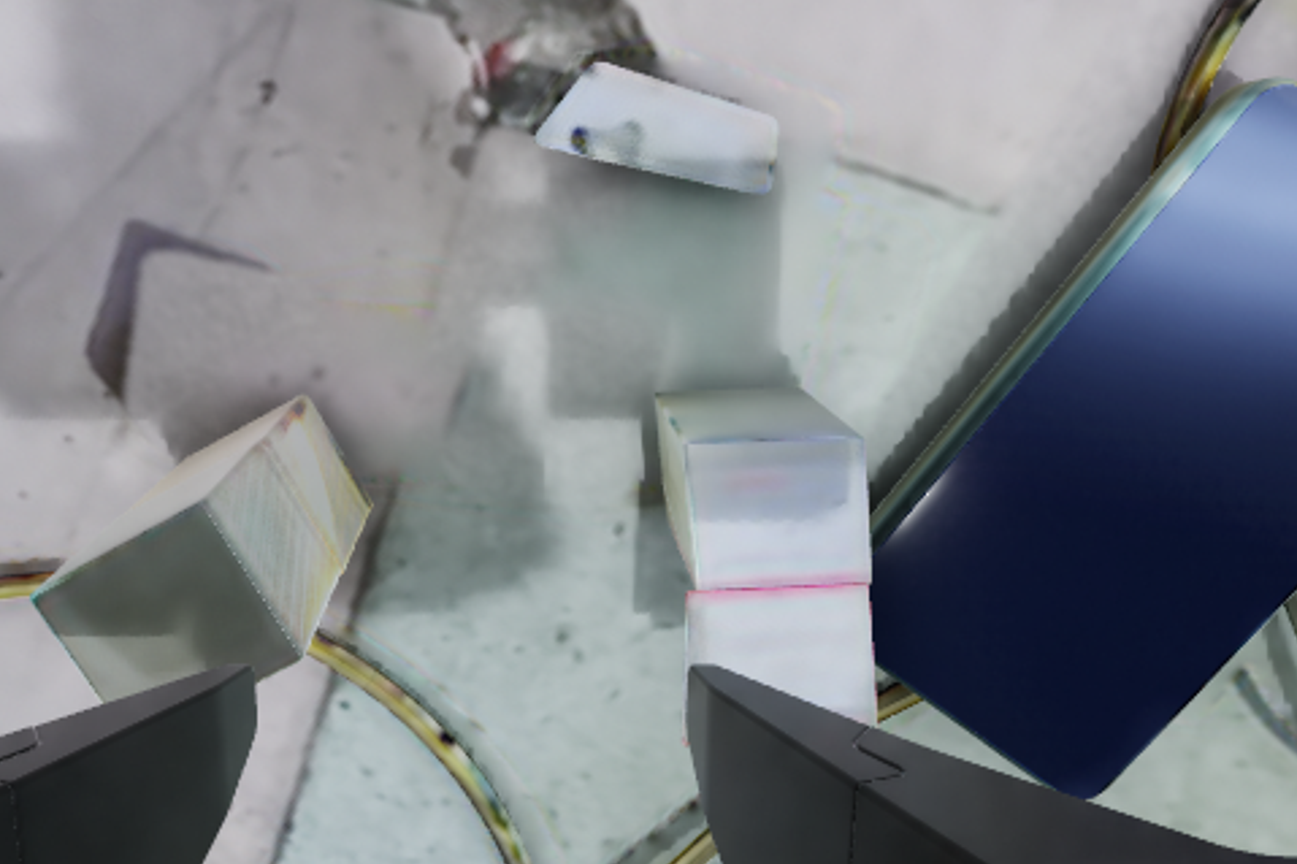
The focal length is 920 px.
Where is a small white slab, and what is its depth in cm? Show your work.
Position in the image: (716, 153)
Edges: (561, 102), (776, 150)
Apparent size = sqrt((776 - 561)^2 + (150 - 102)^2) = 220 px
Actual size: about 4.9 cm
Depth = focal length * actual size / apparent size = 920 * 4.9 / 220 = 20.5 cm
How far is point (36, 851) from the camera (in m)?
0.080
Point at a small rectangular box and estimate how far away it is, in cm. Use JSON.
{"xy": [223, 580], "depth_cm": 15.9}
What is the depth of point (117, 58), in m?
0.216
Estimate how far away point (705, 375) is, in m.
0.230
